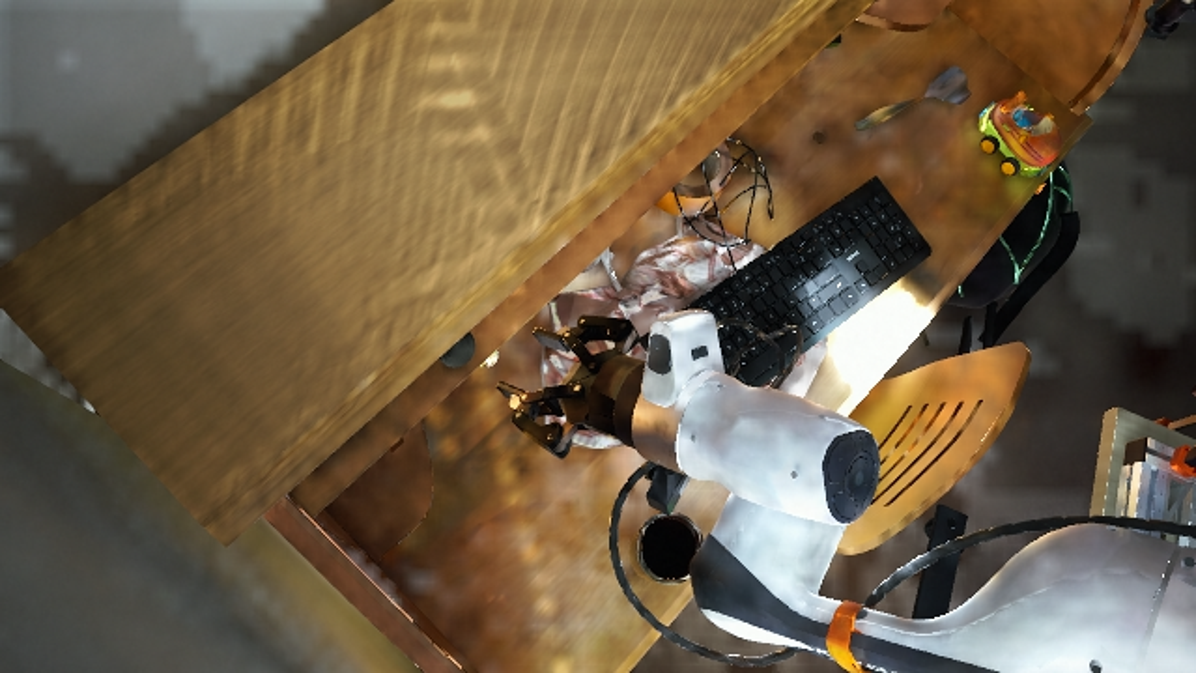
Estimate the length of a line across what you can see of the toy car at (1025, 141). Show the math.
Real size: about 12.7 cm
Edges: (988, 104), (1049, 166)
Size in the image = sqrt((1049 - 988)^2 + (166 - 104)^2) = 87 px
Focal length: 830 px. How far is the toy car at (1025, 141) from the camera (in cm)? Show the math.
Distance = focal length * real size / size in the image = 830 * 12.7 / 87 = 121.2 cm
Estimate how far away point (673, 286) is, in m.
1.049
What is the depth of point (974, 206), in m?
1.199
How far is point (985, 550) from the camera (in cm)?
180.4
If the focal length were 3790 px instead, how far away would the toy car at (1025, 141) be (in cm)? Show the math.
Distance = focal length * real size / size in the image = 3790 * 12.7 / 87 = 553.3 cm
